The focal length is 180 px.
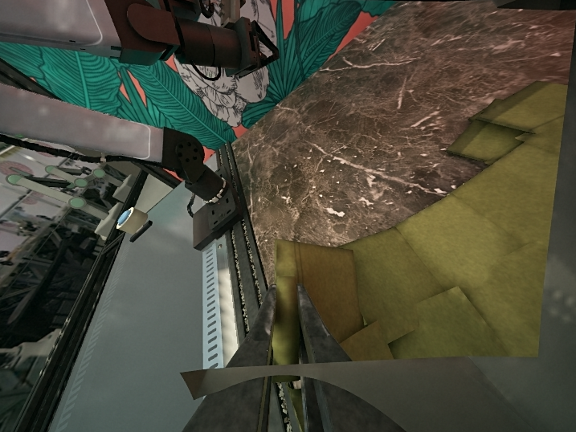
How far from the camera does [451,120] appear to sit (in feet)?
0.79

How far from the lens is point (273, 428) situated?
0.17 metres

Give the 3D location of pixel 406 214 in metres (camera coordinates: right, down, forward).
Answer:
(0.139, -0.001, 0.208)

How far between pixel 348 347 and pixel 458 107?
327mm

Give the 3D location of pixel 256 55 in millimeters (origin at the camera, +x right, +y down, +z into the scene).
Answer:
(-59, -309, 360)

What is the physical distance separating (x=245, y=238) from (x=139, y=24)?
33.0cm

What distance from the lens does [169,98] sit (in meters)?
0.53

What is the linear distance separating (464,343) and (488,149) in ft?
0.64

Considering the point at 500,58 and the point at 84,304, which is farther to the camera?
the point at 84,304

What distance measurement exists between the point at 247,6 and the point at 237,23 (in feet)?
0.68

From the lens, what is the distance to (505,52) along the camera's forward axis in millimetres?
249

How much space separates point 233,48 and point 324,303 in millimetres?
447

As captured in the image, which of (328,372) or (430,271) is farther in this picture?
(430,271)

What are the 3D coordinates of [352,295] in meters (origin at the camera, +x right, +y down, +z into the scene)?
(0.050, 0.062, 0.137)

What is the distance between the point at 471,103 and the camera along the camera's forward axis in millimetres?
238

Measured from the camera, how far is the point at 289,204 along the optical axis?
32.0 centimetres

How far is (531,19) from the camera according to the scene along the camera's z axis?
0.836 ft

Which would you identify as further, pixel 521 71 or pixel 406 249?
pixel 521 71

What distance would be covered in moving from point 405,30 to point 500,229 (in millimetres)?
503

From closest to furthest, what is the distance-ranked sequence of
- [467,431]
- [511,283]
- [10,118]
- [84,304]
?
[467,431] < [511,283] < [10,118] < [84,304]

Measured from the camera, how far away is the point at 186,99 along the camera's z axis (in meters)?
0.54

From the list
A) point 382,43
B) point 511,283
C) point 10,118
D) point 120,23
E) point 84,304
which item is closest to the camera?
point 511,283

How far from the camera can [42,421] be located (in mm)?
441
